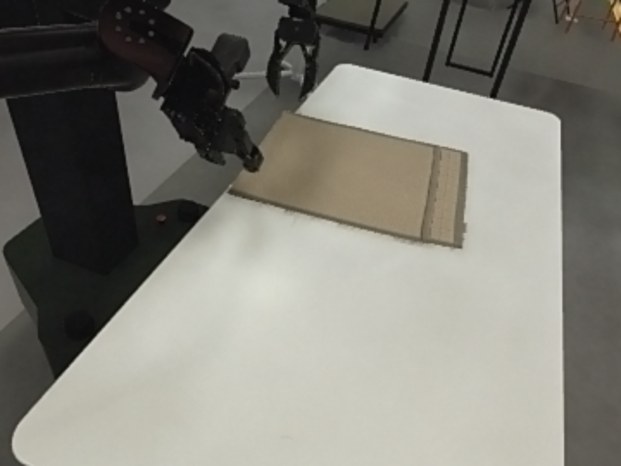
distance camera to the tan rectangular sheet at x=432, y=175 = 104.9 cm
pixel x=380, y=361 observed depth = 71.0 cm
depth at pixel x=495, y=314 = 79.0 cm
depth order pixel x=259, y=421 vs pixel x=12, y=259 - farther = pixel x=12, y=259
